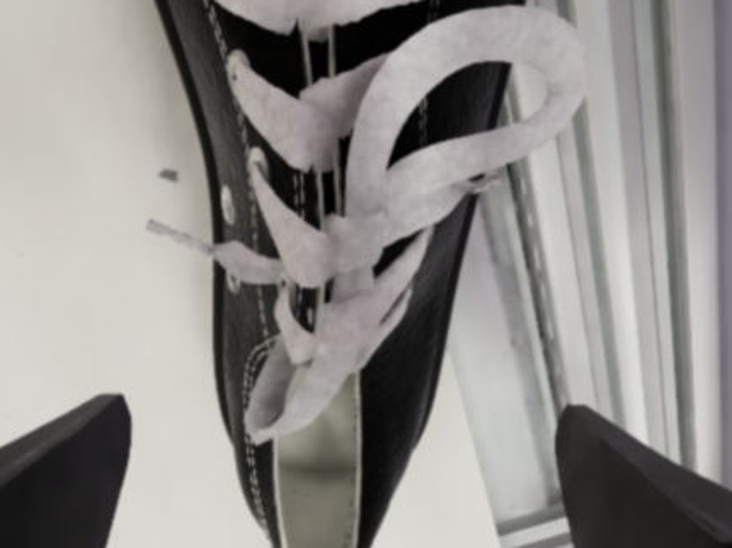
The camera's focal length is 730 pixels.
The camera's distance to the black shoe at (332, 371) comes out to 0.140 m.
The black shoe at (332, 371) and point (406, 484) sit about 0.145 m from each other.
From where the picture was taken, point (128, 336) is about 0.227 m away.
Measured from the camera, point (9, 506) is 0.098 m away.
